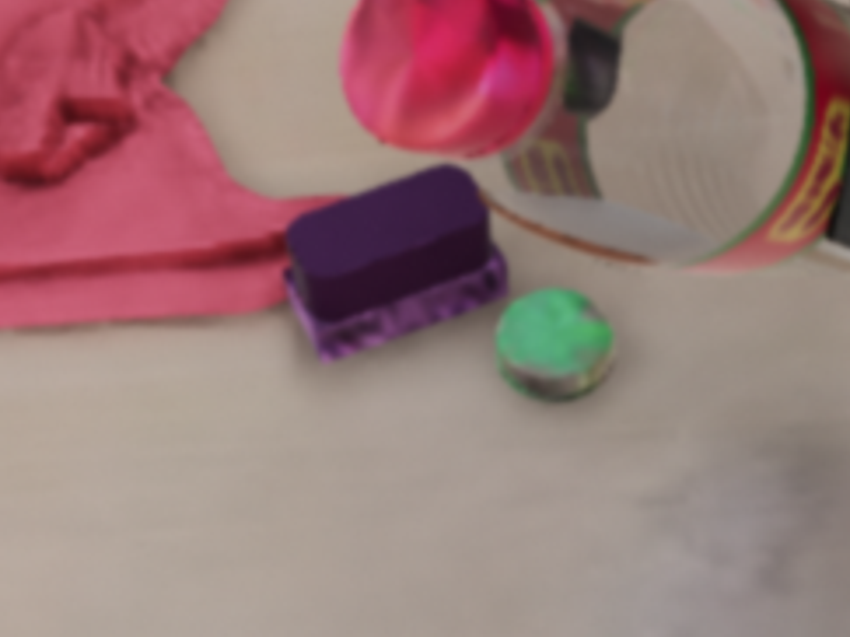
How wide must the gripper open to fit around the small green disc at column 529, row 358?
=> ~3.4 centimeters
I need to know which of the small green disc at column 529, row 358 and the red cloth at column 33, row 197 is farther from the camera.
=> the red cloth
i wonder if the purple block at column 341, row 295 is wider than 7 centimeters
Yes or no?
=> no
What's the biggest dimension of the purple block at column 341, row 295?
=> ~6.6 centimeters
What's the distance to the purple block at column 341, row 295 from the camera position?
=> ~52.4 centimeters
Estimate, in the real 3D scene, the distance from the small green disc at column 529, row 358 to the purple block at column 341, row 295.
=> ~5.9 centimeters
